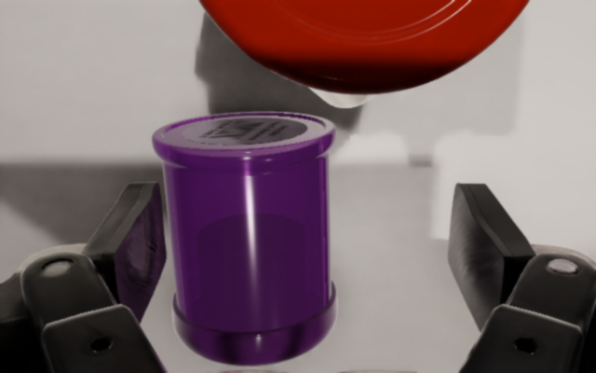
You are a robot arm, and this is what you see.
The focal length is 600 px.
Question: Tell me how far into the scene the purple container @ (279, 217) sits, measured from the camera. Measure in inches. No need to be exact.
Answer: 6

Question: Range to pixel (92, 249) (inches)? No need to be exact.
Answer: 4

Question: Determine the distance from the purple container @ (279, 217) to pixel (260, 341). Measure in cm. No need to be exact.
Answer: 3

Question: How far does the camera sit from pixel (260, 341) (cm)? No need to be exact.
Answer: 15

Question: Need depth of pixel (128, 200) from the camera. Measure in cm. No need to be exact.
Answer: 13

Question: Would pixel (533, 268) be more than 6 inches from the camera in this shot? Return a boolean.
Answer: False

